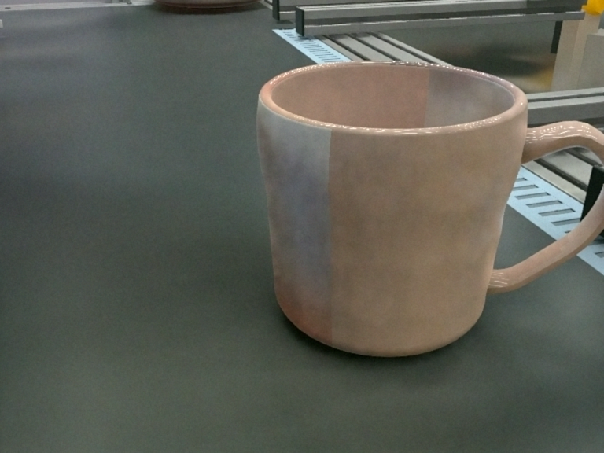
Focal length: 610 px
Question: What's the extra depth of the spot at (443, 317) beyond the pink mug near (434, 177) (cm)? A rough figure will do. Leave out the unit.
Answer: 3

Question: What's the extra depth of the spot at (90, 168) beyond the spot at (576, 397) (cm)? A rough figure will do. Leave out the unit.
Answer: 18

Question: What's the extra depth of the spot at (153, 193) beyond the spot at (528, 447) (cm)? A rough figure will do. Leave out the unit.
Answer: 16

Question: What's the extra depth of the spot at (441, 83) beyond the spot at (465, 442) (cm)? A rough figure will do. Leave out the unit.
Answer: 6

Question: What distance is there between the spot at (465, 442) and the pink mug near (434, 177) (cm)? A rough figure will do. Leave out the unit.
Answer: 8

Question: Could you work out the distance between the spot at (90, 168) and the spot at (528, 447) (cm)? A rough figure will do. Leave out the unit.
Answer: 30

